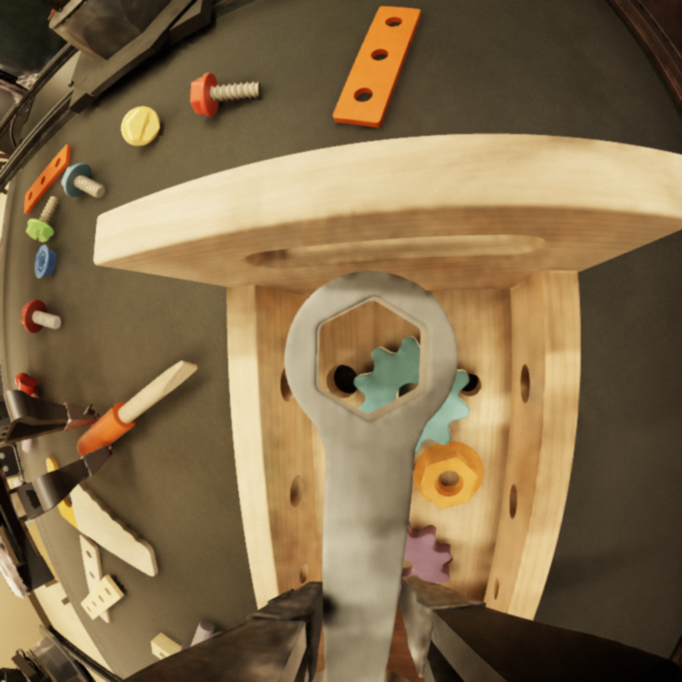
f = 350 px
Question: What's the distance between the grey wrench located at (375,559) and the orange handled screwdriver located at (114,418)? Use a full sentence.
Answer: A string stretched from the grey wrench located at (375,559) to the orange handled screwdriver located at (114,418) would measure 20.2 cm.

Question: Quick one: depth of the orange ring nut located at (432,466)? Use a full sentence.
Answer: The camera is separated from the orange ring nut located at (432,466) by 14.6 cm.

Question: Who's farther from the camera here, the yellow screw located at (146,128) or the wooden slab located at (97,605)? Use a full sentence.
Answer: Of the yellow screw located at (146,128) and the wooden slab located at (97,605), the camera is farther from the wooden slab.

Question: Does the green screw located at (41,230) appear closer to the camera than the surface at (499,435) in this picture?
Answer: No

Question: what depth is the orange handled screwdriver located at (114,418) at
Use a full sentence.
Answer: The z-distance from the camera to the orange handled screwdriver located at (114,418) is 19.6 cm.

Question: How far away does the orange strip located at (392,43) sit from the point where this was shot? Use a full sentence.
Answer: The distance between the lens and the orange strip located at (392,43) is 16.5 cm.

